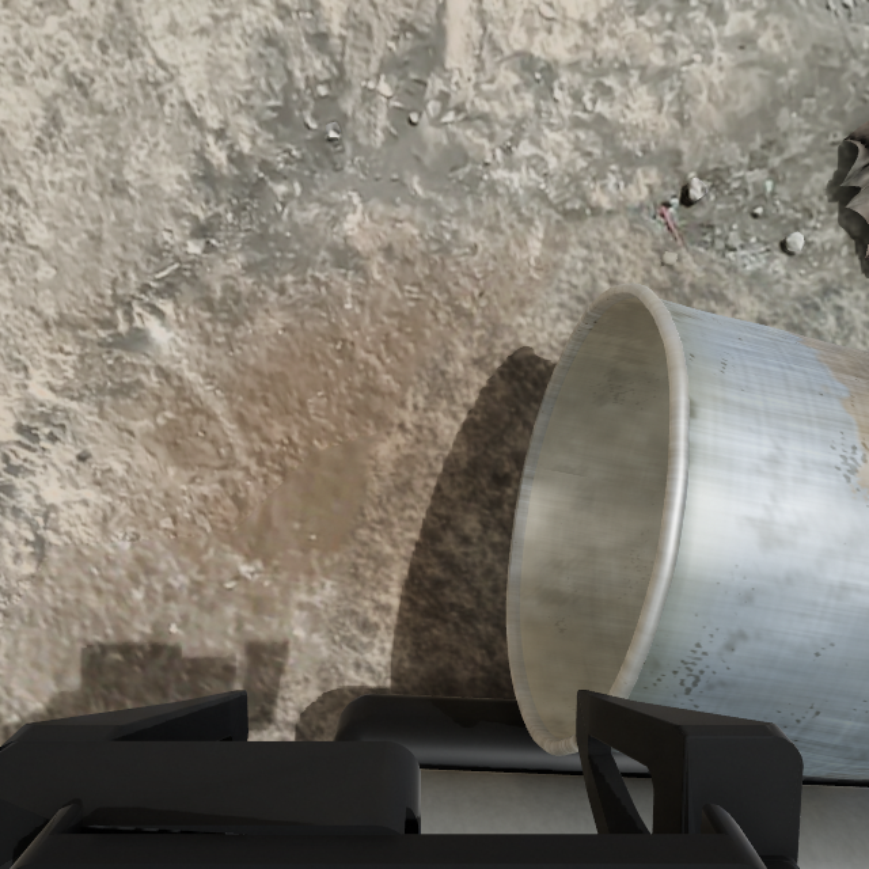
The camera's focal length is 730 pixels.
(1) How far laterally do the gripper fingers have to travel to be aligned with pixel 834,588 (m)? Just the number. Count right as positive.
Solution: +0.168
(2) If the end effector should aim straight at pixel 591,368, what in-plane move is needed (m)? Just the number. Use signs: + is right and up.
Solution: (+0.111, +0.087)
(3) distance gripper fingertips→pixel 522,777 (m)? Just the number.
Solution: 0.261
(4) In gripper-forward terms, how far away is pixel 834,588 from the tips (m)? Just the number.
Solution: 0.097
